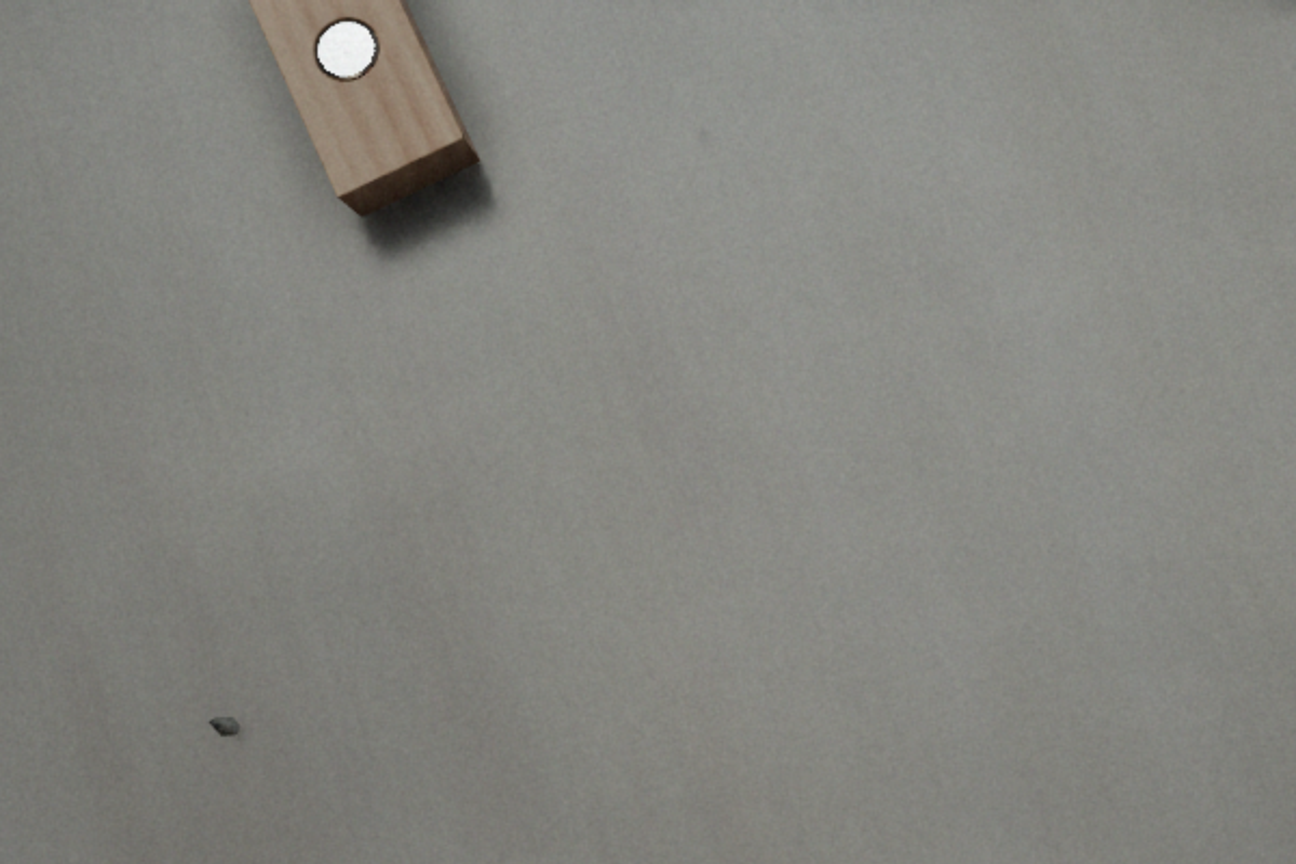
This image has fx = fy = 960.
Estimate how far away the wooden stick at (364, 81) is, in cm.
12.0
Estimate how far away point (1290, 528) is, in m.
0.119
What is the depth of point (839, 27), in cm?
12.7
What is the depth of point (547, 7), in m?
0.128
